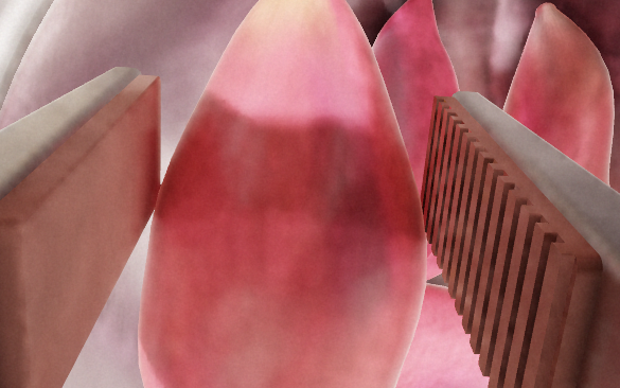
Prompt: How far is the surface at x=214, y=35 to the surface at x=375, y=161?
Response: 12.8 centimeters

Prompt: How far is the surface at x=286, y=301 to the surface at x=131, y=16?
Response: 10.8 centimeters

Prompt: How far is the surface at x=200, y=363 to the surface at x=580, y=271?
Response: 5.7 centimeters

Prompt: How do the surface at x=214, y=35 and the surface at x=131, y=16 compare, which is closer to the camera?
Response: the surface at x=131, y=16

